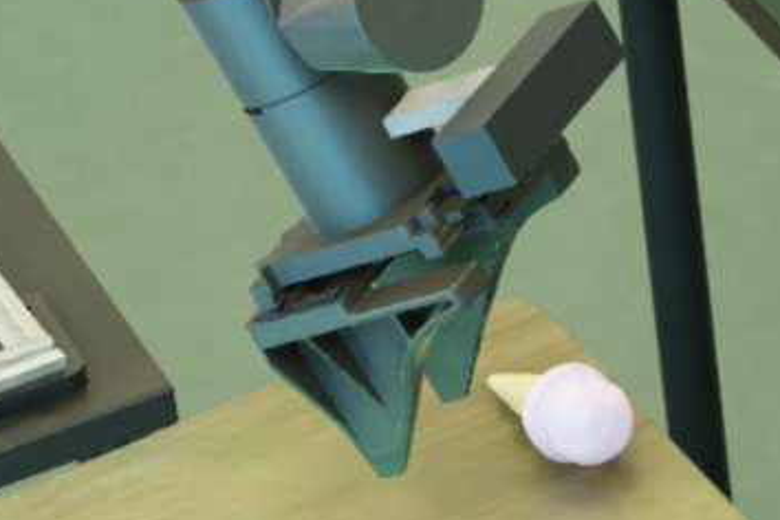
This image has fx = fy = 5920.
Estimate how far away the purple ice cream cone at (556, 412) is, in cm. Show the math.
True size ≈ 4.0 cm
Opposite edges: (529, 434), (603, 377)
Size in pixels = √((603 − 529)² + (434 − 377)²) = 93 px
Depth = focal length × true size / size in pixels = 5920 × 4.0 / 93 = 254.6 cm
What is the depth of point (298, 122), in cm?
215.3
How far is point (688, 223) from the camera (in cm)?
319.3
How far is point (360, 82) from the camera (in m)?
2.15
